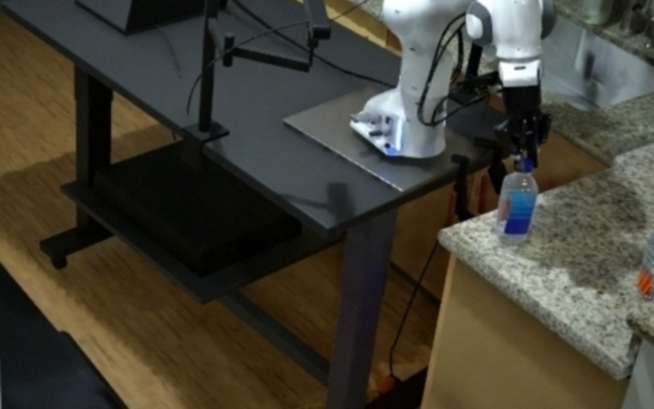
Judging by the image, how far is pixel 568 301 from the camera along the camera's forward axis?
2.358m

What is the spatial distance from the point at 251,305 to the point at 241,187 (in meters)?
0.408

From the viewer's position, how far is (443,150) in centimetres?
277.1

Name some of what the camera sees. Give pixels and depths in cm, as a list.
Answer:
- kitchen cabinet (450, 276): 258.0 cm
- water bottle (653, 273): 233.6 cm

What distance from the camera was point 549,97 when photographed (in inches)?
120.59

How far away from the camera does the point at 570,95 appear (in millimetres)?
3559

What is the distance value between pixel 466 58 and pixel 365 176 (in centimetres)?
63.7

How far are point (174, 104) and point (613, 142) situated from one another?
1.026m

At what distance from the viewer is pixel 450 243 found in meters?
2.510

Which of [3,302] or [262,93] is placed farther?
[262,93]

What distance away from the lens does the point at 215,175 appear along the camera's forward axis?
11.555 ft

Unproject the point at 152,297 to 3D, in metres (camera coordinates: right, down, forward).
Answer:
(-0.504, 0.269, 3.611)

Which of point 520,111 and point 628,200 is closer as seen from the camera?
point 520,111

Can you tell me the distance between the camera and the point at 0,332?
7.437 ft

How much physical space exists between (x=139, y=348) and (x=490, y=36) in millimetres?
1530

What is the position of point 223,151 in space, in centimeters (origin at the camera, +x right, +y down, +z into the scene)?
(-22.7, -11.7, 274.2)

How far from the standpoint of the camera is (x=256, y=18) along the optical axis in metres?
3.237

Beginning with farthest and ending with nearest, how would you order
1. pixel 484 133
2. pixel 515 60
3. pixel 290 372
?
pixel 290 372 → pixel 484 133 → pixel 515 60
